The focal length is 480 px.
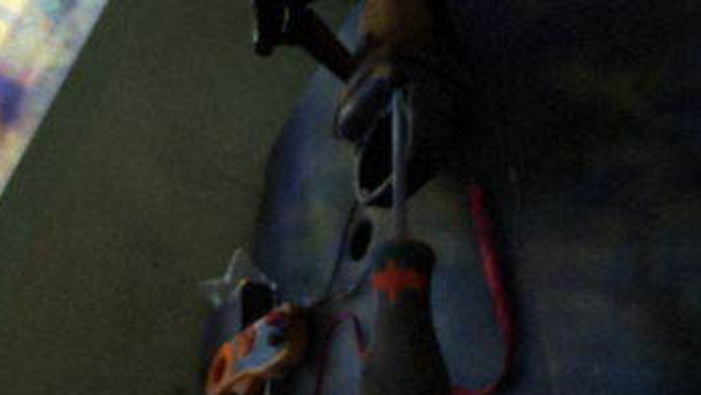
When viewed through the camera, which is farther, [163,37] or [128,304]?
[163,37]

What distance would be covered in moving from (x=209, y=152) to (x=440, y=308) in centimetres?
69.3

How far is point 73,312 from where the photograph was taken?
665mm

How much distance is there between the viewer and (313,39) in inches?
11.63

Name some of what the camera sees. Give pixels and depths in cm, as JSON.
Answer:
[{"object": "red probe", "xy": [505, 321], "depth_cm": 22.3}]

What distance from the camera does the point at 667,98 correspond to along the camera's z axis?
0.604ft

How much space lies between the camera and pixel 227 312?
58.9 cm

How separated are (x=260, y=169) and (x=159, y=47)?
31.2 centimetres

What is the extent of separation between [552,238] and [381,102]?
0.134 m

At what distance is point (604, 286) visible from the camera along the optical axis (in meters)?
0.186

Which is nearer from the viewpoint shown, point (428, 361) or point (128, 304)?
point (428, 361)

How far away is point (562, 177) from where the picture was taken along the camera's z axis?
224 mm

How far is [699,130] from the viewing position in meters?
0.168

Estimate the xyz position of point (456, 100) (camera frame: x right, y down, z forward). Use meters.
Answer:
(0.067, -0.059, 0.288)

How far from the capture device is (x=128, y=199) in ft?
2.544

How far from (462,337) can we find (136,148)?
72.1cm

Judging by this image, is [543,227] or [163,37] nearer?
[543,227]

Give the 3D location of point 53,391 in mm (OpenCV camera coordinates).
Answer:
(-360, 240, 614)
